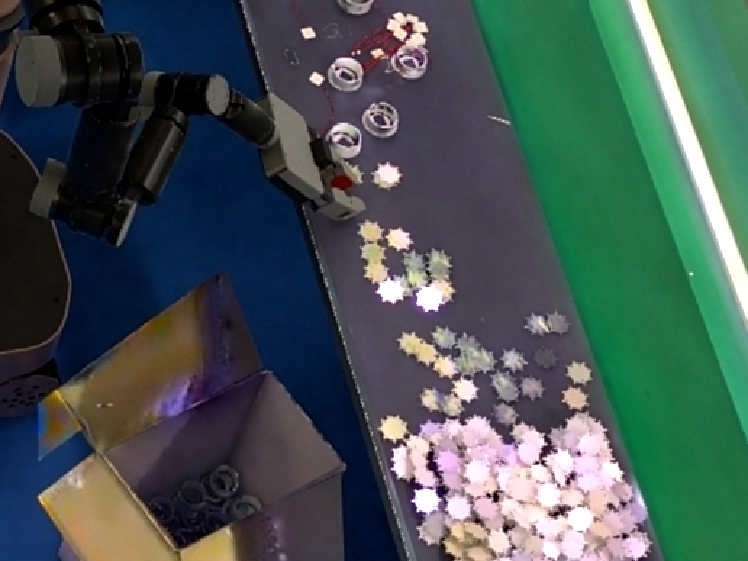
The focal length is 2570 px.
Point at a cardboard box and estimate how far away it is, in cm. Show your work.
Pixel: (180, 429)
Endpoints: (58, 555), (298, 407)
Span in the image = sqrt((298 - 58)**2 + (555 - 407)**2) = 282 px
Physical span ~ 49.8 cm
Distance = focal length * physical span / span in the image = 2570 * 49.8 / 282 = 453.9 cm
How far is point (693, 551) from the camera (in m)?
3.850
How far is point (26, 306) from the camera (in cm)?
442.0
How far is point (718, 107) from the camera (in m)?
4.329
